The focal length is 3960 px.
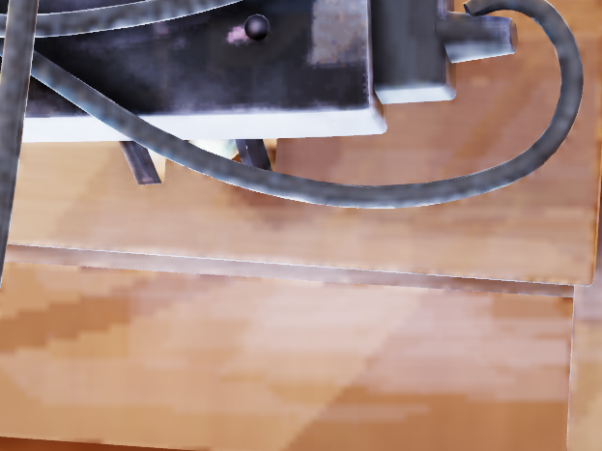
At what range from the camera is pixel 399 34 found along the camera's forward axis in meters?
0.815

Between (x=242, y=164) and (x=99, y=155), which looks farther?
(x=99, y=155)

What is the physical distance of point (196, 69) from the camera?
2.680 feet

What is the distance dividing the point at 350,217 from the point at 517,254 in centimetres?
4.5

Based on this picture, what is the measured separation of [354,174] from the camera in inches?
40.69

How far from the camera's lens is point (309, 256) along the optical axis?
1.042m

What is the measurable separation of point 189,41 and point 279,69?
0.066ft

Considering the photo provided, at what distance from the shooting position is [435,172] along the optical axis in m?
1.031

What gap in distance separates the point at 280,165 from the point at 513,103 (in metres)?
0.064

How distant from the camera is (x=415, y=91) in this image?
0.815 metres

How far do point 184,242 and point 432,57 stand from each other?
24.3 centimetres

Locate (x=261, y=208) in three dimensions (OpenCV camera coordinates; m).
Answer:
(-0.010, -0.005, 1.040)

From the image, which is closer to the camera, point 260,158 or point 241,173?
point 241,173

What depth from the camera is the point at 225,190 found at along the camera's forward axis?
103.9cm

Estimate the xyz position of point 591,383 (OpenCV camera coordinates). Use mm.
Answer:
(78, 43, 1066)

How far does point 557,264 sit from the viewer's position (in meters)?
1.034

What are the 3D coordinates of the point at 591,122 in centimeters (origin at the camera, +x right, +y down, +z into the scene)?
(7.5, -2.7, 102.1)

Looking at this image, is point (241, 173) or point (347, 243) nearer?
point (241, 173)

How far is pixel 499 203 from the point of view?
3.383 ft
